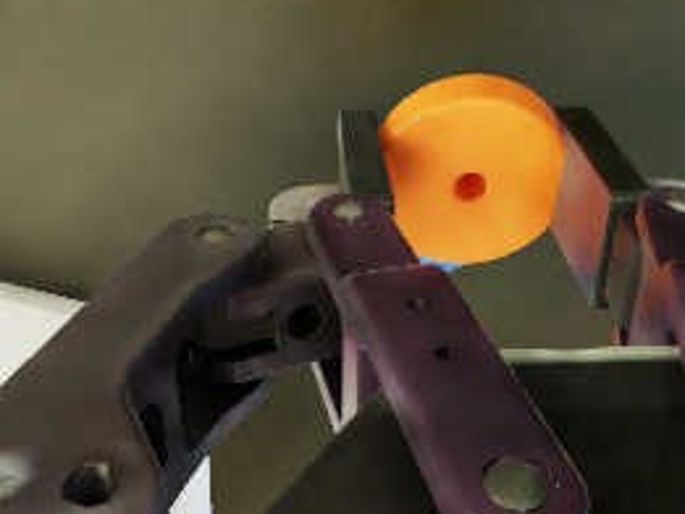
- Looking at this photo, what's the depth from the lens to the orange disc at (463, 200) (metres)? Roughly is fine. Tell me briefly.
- I'd estimate 0.17 m.
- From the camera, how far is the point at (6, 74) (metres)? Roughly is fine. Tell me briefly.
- Roughly 0.20 m.
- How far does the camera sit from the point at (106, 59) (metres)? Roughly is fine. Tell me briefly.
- It's roughly 0.19 m from the lens.
